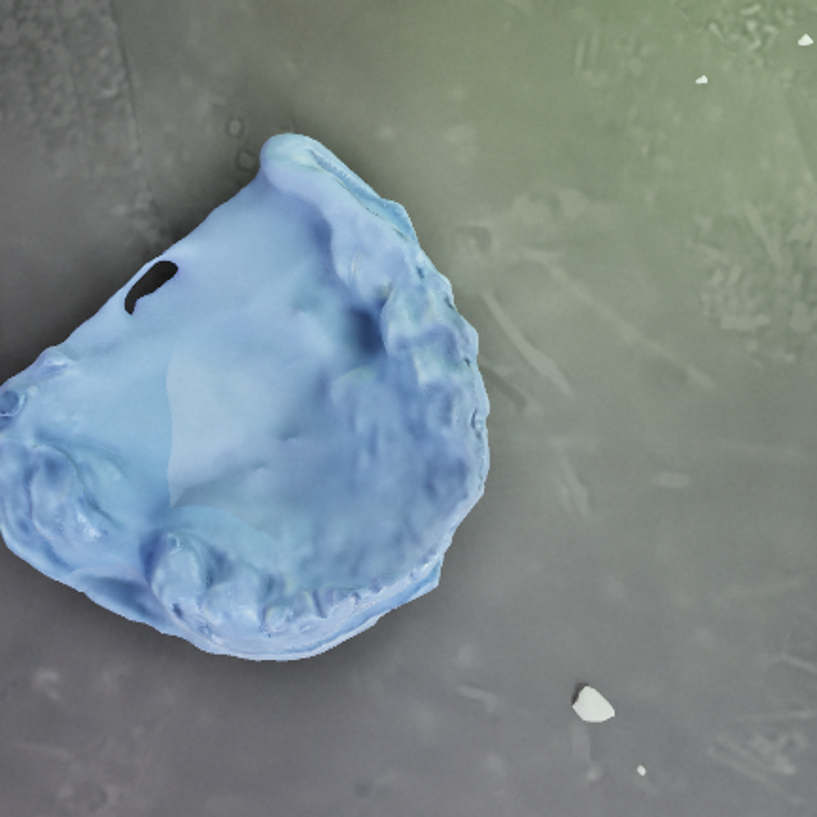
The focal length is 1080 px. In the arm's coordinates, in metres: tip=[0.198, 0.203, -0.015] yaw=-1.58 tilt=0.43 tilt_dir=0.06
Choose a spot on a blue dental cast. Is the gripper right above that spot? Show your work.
Blue dental cast: pixel (275, 394)
Where the gripper would land: (290, 577)
Offset right in the image ≈ -0.002 m
Offset up in the image ≈ 0.026 m
Image right, in the arm's axes = (cos(yaw), sin(yaw)) = (cos(-1.58), sin(-1.58)) = (-0.009, -1.000)
Image up, in the arm's axes = (-sin(yaw), cos(yaw)) = (1.000, -0.009)
Move = offset right × image right + offset up × image up = -0.002 × (-0.009, -1.000) + 0.026 × (1.000, -0.009) = (0.026, 0.002) m
New position = tip + move = (0.198, 0.203) + (0.026, 0.002) = (0.224, 0.205) m
Distance to move = √(0.026² + 0.002²) = 0.026 m
Lined up (within 0.02 m)? 0.026 ≥ 0.02, so no
